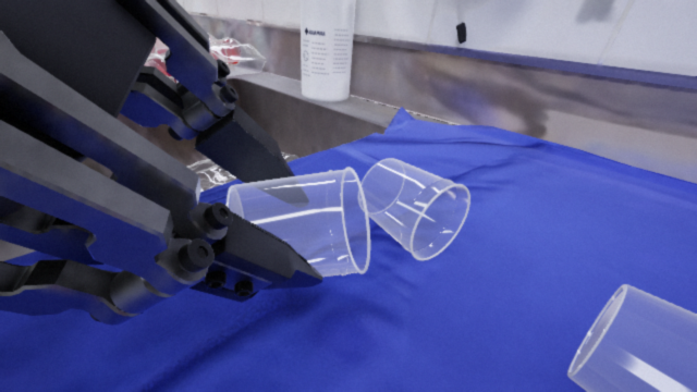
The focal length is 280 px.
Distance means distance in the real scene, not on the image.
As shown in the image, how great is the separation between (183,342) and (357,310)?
77mm

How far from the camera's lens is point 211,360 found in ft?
0.37

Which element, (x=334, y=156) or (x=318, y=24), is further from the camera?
(x=318, y=24)

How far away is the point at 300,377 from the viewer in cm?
11.1

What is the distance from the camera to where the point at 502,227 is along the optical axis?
208mm

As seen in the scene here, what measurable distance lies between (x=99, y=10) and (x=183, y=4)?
1029mm

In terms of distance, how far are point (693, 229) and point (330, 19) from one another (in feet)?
1.51

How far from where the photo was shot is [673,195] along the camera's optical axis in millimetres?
273

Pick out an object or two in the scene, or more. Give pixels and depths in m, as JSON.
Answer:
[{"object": "white bottle", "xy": [327, 50], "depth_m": 0.443}]

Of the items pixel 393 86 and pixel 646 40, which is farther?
pixel 393 86

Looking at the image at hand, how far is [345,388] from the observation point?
0.11m

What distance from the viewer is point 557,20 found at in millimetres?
309

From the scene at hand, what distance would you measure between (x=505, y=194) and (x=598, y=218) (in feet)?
0.23

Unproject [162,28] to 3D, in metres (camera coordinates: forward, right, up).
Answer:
(0.081, -0.053, 0.048)

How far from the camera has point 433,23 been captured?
394mm

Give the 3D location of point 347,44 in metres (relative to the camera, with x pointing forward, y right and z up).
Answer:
(0.454, -0.001, 0.244)

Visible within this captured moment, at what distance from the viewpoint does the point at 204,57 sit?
0.09 m

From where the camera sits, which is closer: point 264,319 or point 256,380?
point 256,380
